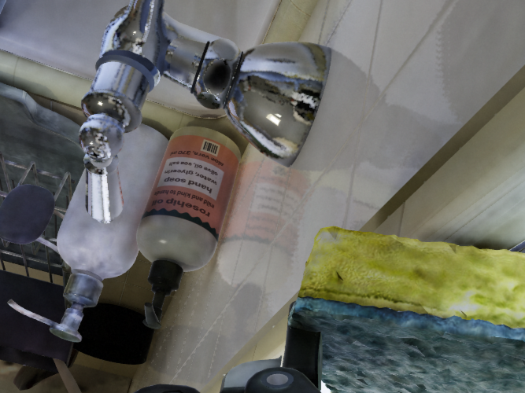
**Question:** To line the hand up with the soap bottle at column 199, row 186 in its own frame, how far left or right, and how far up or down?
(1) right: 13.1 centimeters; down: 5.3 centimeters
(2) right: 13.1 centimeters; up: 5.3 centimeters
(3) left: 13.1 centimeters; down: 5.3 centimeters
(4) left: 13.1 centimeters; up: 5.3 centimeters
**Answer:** 3

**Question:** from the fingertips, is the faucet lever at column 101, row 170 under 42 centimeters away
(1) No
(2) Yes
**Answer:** 2

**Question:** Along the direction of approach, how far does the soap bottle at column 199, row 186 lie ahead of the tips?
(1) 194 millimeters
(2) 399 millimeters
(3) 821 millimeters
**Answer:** 2

